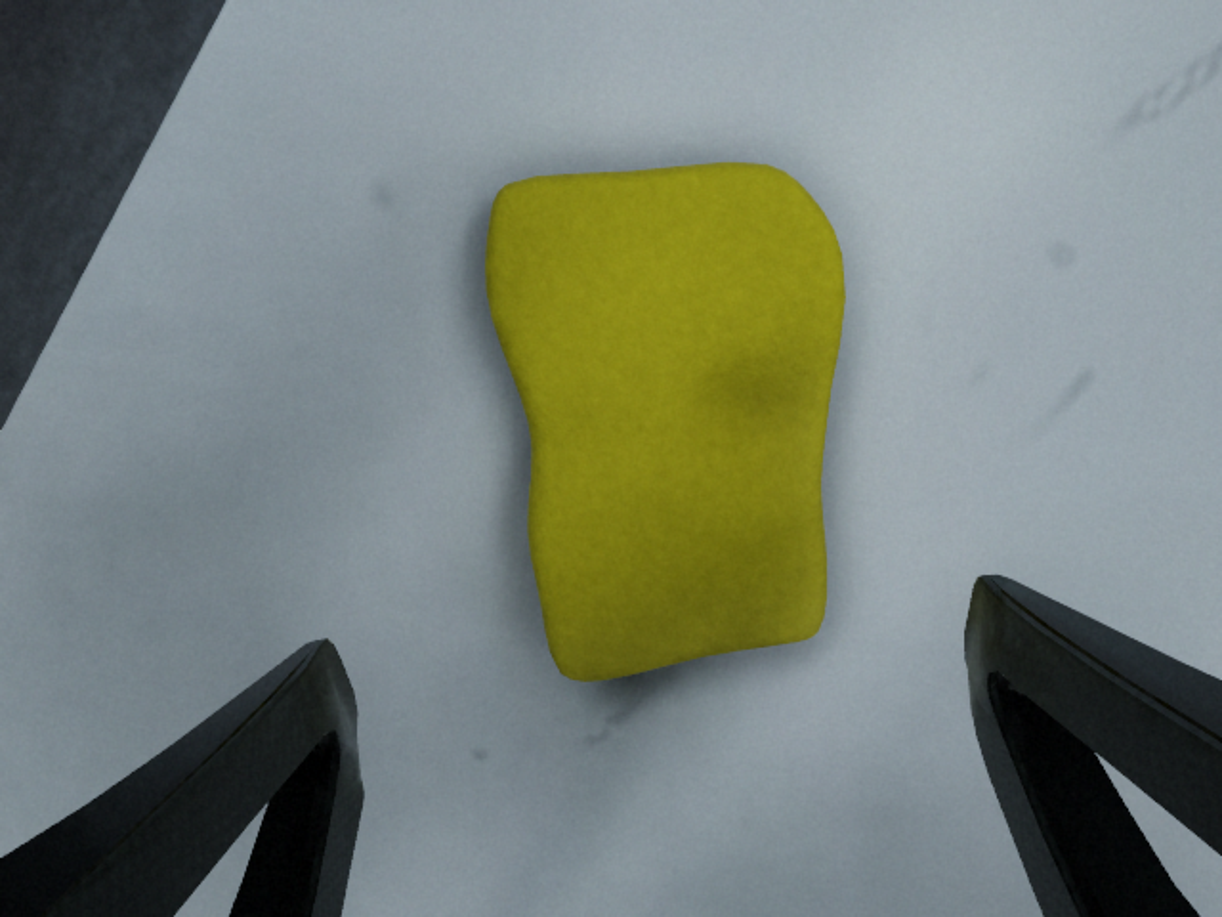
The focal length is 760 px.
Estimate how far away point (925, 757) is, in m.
0.180
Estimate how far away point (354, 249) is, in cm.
14.7
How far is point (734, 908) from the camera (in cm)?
19.3
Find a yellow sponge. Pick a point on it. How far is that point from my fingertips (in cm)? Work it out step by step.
Where the fingertips would meet: pixel (648, 650), depth ≈ 10.2 cm
Yellow sponge: pixel (705, 532), depth ≈ 14.1 cm
Ahead = object depth - fingertip depth = 14.1 - 10.2 = 3.9 cm
Right of the fingertips ≈ 1.3 cm
Down from the fingertips ≈ -1.2 cm
Straight-line distance = √(ahead² + right² + down²) = √(3.9² + 1.3² + (-1.2)²) = 4.3 cm
